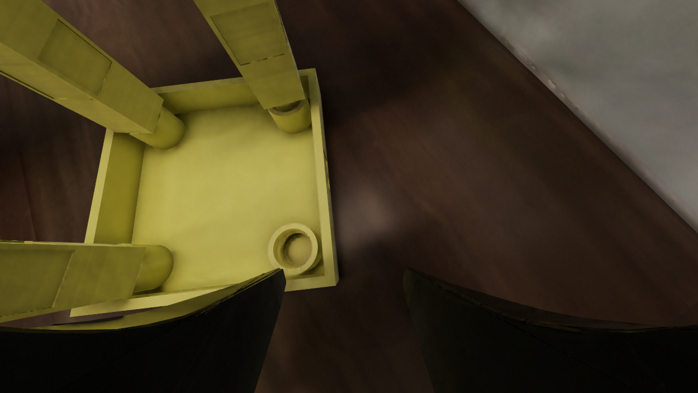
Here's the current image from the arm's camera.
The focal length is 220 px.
**camera to the yellow table leg at pixel (46, 273) longer than camera to the point at (225, 236)?
Options: Yes | No**
No

**i need the depth for the point at (130, 140)
Options: 17.5 cm | 8.7 cm**
17.5 cm

**What's the camera's distance to the point at (354, 284)?
Options: 34.5 cm | 3.5 cm | 16.0 cm | 7.5 cm**
16.0 cm

**Give the range difference of the point at (669, 272) relative to the point at (82, 255).
Options: 9.8 cm | 1.2 cm | 2.5 cm | 4.9 cm**
4.9 cm

